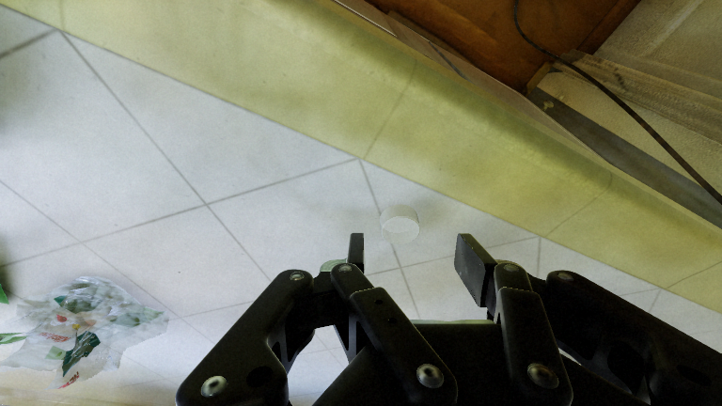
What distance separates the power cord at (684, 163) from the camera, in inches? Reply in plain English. Relative to the camera, the power cord at (684, 163) sits at a depth of 17.5 in.
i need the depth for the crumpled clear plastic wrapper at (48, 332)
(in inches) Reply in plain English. Along the camera's viewing axis, the crumpled clear plastic wrapper at (48, 332) is 8.6 in out.
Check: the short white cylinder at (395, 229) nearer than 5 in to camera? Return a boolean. False
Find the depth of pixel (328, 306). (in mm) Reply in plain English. In camera coordinates, pixel (328, 306) has a depth of 113 mm.
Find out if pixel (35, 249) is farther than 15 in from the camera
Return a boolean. False
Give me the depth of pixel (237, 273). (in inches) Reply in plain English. The camera is separated from pixel (237, 273) by 9.6 in.
